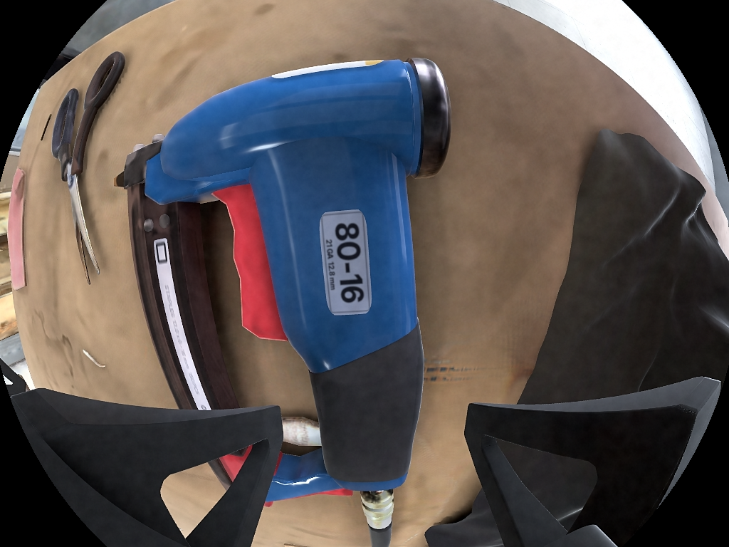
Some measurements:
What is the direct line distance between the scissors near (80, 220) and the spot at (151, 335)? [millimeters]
approx. 112mm
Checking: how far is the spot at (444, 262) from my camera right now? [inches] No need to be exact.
approx. 4in
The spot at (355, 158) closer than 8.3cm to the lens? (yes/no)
yes
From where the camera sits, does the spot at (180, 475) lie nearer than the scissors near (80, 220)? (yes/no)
no
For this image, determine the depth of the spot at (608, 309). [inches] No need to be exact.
approx. 4in
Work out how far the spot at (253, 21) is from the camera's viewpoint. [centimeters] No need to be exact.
approx. 9cm
